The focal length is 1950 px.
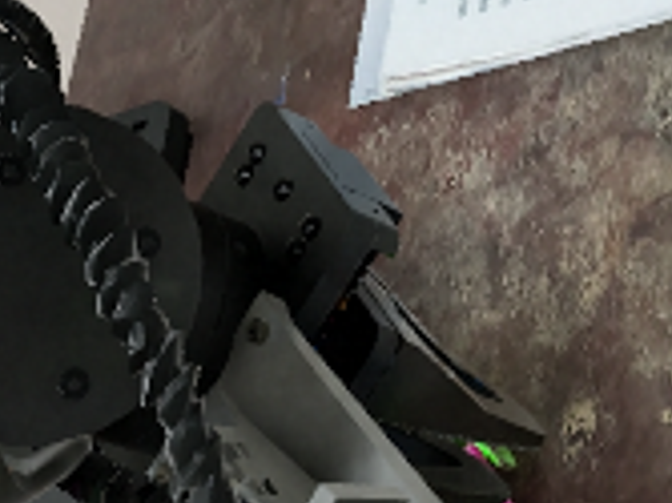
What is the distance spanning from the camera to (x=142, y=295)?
0.271 metres

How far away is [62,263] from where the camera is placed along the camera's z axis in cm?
32.6

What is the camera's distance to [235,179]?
456 millimetres

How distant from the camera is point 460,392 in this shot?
0.452 metres

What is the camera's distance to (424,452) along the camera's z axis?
1.629 feet

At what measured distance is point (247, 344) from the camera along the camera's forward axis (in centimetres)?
41.9

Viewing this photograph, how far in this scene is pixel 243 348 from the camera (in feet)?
1.378

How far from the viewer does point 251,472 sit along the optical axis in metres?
0.389

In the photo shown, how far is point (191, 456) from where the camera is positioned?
273 millimetres
